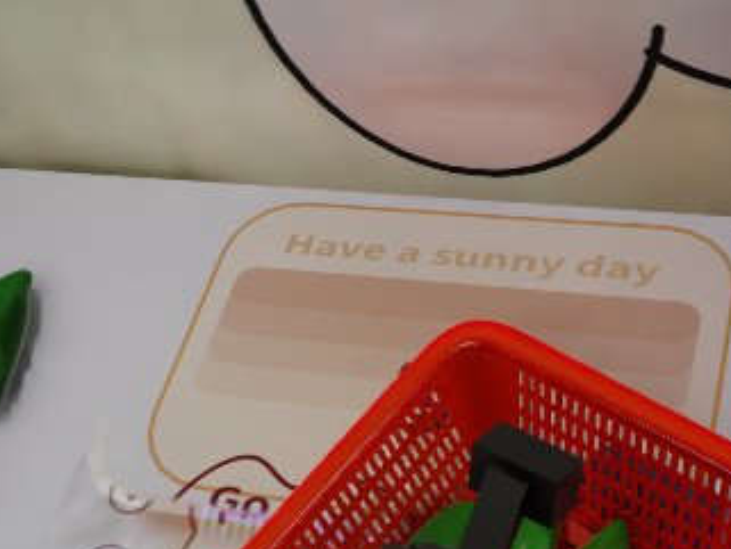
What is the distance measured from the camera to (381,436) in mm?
751

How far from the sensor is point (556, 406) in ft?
2.49

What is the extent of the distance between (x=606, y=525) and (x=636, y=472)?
0.187 ft

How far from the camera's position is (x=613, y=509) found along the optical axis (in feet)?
2.53

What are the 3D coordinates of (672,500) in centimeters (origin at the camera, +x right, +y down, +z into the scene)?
(16.0, 11.7, 73.0)

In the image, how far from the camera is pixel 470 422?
31.44 inches

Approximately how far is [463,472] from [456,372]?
65 mm

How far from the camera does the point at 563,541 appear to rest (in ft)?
2.59

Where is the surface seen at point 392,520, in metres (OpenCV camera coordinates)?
(0.015, 0.136, 0.774)

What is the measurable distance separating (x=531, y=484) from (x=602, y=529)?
0.634ft

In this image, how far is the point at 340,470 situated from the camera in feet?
2.43

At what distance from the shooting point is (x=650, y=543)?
0.76 m

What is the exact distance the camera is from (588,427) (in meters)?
0.75

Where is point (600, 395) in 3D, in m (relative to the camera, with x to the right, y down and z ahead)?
(0.122, 0.063, 0.735)

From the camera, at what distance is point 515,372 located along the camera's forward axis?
76.7 centimetres
